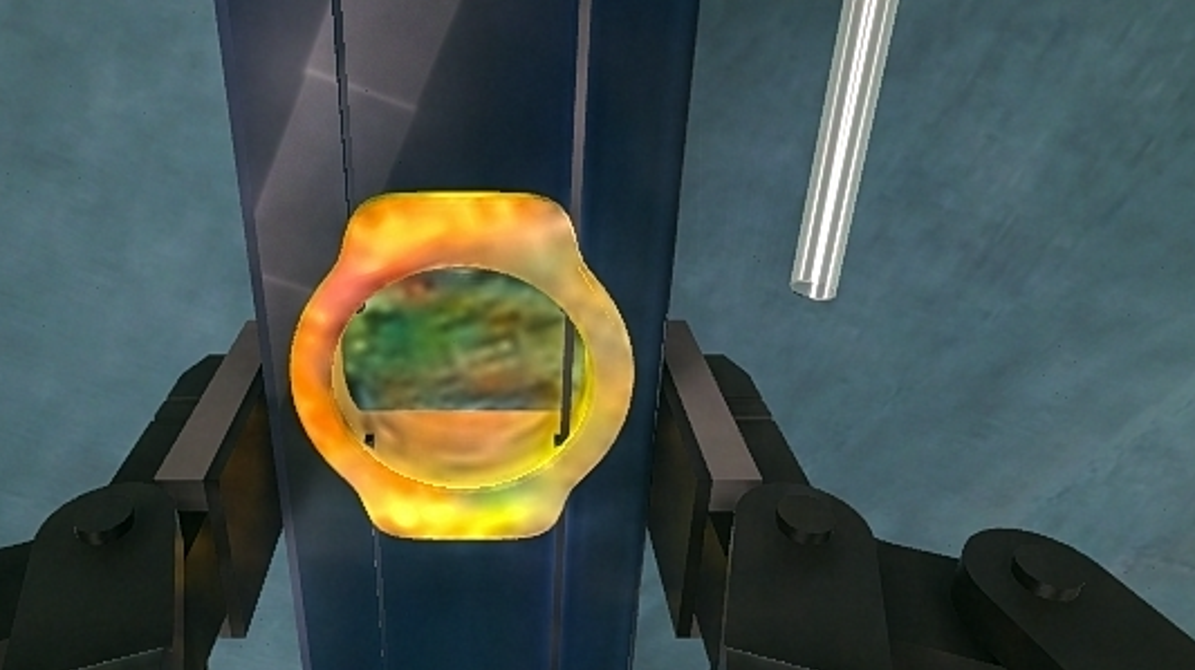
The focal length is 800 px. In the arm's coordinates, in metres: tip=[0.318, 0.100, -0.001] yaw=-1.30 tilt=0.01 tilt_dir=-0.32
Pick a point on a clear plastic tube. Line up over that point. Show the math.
Clear plastic tube: at (828, 182)
Where the gripper would land: (473, 193)
Gap right in the image ≈ 0.081 m
Gap up in the image ≈ 0.005 m
Image right, in the arm's axes = (cos(yaw), sin(yaw)) = (cos(-1.30), sin(-1.30)) = (0.267, -0.964)
Image up, in the arm's axes = (-sin(yaw), cos(yaw)) = (0.964, 0.267)
Move = gap right × image right + gap up × image up = 0.081 × (0.267, -0.964) + 0.005 × (0.964, 0.267) = (0.026, -0.077) m
Goal = tip + move = (0.318, 0.100) + (0.026, -0.077) = (0.344, 0.023) m
Length of the move = √(0.026² + (-0.077)²) = 0.081 m
Lined up before the move (within 0.02 m)? 0.081 ≥ 0.02, so no
